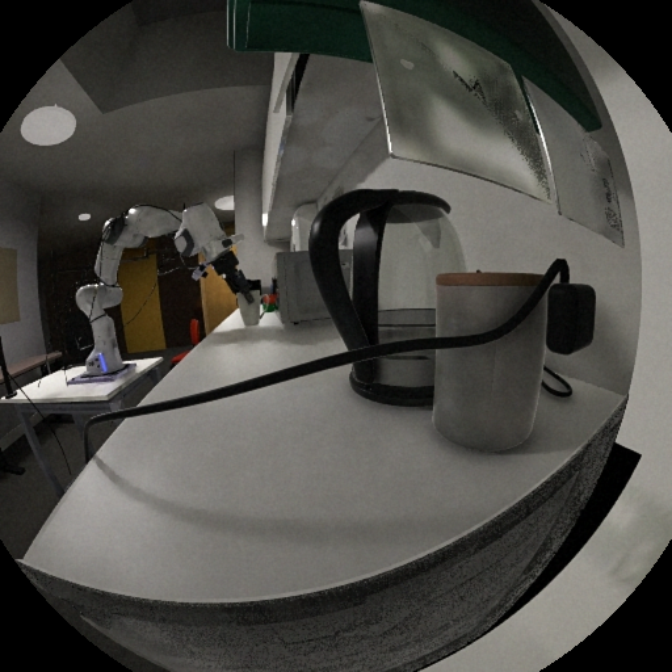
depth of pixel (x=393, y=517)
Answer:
13.1 centimetres
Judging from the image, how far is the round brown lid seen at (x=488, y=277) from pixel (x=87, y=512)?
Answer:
32.8 centimetres
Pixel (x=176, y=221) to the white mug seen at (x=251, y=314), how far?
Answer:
46.1 centimetres
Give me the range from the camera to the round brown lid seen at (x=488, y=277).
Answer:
15.5 centimetres
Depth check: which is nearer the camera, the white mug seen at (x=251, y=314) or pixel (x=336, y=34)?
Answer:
pixel (x=336, y=34)
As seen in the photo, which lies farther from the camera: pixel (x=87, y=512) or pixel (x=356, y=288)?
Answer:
pixel (x=356, y=288)
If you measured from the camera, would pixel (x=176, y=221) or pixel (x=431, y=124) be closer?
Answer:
pixel (x=431, y=124)
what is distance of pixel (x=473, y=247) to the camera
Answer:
44.1 centimetres
